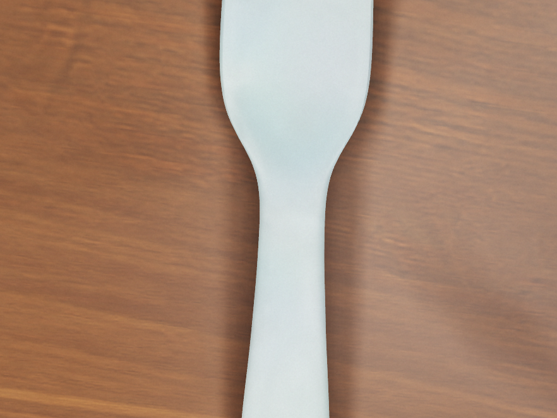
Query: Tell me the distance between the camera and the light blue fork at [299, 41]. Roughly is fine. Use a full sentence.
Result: Relative to the camera, the light blue fork at [299, 41] sits at a depth of 0.13 m.
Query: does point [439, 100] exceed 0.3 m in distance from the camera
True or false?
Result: false
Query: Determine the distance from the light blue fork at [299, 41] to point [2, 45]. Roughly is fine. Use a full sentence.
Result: A straight line from the light blue fork at [299, 41] to point [2, 45] would be 0.05 m long.
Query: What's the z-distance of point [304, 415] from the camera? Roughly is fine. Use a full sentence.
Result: The depth of point [304, 415] is 0.17 m.
